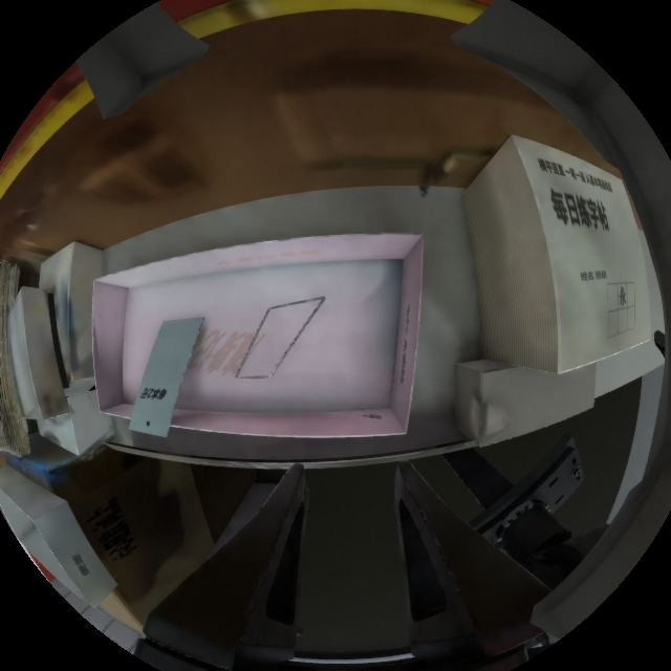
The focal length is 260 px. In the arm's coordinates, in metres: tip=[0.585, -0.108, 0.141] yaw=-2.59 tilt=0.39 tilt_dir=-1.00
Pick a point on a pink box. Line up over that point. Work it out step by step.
Pink box: pixel (295, 363)
Going straight down, the gripper lands at: (347, 386)
Error right in the picture ≈ -0.053 m
Error up in the picture ≈ 0.025 m
Picture right, in the arm's axes = (cos(yaw), sin(yaw)) = (cos(-2.59), sin(-2.59)) = (-0.852, -0.524)
Picture up, in the arm's axes = (-sin(yaw), cos(yaw)) = (0.524, -0.852)
Move = error right · picture right + error up · picture up = -0.053 · (-0.852, -0.524) + 0.025 · (0.524, -0.852) = (0.058, 0.006) m
New position = tip + move = (0.585, -0.108) + (0.058, 0.006) = (0.643, -0.102) m
Distance to move = √(0.058² + 0.006²) = 0.058 m
Lined up to begin with (within 0.02 m)? 0.058 ≥ 0.02, so no
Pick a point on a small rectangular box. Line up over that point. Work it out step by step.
Small rectangular box: pixel (50, 394)
Going straight down, the gripper lands at: (347, 386)
Error right in the picture ≈ -0.355 m
Error up in the picture ≈ -0.010 m
Picture right, in the arm's axes = (cos(yaw), sin(yaw)) = (cos(-2.59), sin(-2.59)) = (-0.852, -0.524)
Picture up, in the arm's axes = (-sin(yaw), cos(yaw)) = (0.524, -0.852)
Move = error right · picture right + error up · picture up = -0.355 · (-0.852, -0.524) + (-0.010) · (0.524, -0.852) = (0.297, 0.195) m
New position = tip + move = (0.585, -0.108) + (0.297, 0.195) = (0.882, 0.087) m
Distance to move = √(0.297² + 0.195²) = 0.355 m
Lined up to begin with (within 0.02 m)? 0.355 ≥ 0.02, so no
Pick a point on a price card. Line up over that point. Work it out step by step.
Price card: pixel (152, 416)
Going straight down, the gripper lands at: (347, 386)
Error right in the picture ≈ -0.200 m
Error up in the picture ≈ -0.026 m
Picture right, in the arm's axes = (cos(yaw), sin(yaw)) = (cos(-2.59), sin(-2.59)) = (-0.852, -0.524)
Picture up, in the arm's axes = (-sin(yaw), cos(yaw)) = (0.524, -0.852)
Move = error right · picture right + error up · picture up = -0.200 · (-0.852, -0.524) + (-0.026) · (0.524, -0.852) = (0.157, 0.127) m
New position = tip + move = (0.585, -0.108) + (0.157, 0.127) = (0.742, 0.019) m
Distance to move = √(0.157² + 0.127²) = 0.202 m
Lined up to begin with (within 0.02 m)? 0.202 ≥ 0.02, so no
